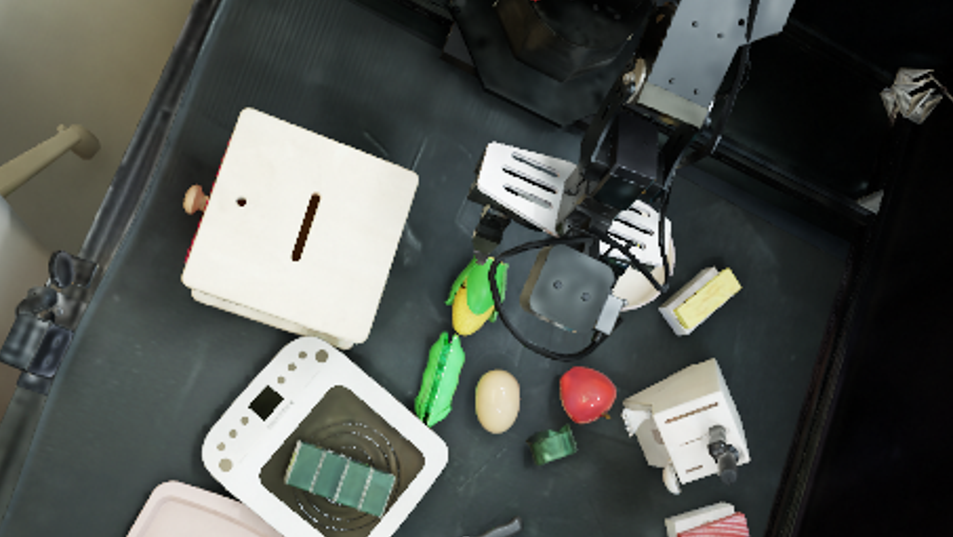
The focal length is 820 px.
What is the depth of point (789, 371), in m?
0.903
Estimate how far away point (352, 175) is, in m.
0.667
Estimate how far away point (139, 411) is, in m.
0.720
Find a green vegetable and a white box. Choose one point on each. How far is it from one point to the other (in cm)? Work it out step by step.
Green vegetable: pixel (440, 356), depth ≈ 77.3 cm
White box: pixel (331, 209), depth ≈ 66.1 cm
Gap across the image ≈ 14.6 cm
Depth gap = 77.3 − 66.1 = 11.2 cm
Distance = √(gap across the image² + depth gap²) = √(14.6² + 11.2²) = 18.4 cm
